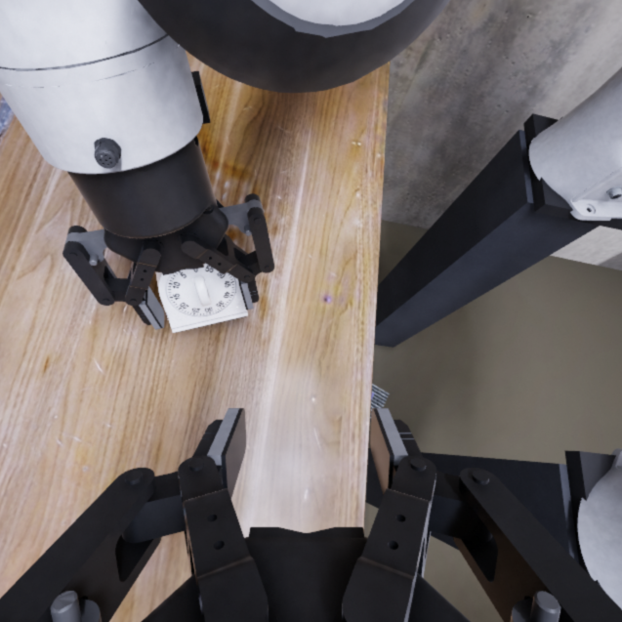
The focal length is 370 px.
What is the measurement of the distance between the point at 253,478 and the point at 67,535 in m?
0.287

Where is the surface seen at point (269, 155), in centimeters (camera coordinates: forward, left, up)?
(49.1, 5.6, 20.6)

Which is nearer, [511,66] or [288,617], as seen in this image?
[288,617]

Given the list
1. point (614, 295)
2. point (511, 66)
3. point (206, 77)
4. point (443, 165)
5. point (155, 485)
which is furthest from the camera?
point (614, 295)

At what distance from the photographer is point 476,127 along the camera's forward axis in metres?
1.092

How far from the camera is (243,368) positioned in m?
0.396

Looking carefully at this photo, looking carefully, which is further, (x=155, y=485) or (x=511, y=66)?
(x=511, y=66)

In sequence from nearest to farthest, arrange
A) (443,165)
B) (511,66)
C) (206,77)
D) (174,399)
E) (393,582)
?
(393,582) < (174,399) < (206,77) < (511,66) < (443,165)

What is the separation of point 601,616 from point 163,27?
174mm

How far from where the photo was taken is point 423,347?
1396 mm

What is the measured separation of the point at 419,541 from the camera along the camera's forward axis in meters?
0.089

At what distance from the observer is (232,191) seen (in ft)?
1.520

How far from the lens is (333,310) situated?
0.436 metres

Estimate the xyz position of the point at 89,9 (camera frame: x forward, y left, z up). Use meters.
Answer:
(0.139, 0.083, 0.113)

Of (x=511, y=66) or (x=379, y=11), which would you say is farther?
(x=511, y=66)

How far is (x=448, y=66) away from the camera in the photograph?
0.939 metres

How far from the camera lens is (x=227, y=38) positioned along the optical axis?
0.092 metres

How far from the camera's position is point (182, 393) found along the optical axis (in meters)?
0.377

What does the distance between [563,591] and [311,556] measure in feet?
0.187

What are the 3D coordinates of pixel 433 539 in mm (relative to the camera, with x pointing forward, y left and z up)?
(1187, -391, -732)

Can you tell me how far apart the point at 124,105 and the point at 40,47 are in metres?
0.032

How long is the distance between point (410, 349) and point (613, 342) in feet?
3.010

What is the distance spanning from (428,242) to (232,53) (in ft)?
2.747
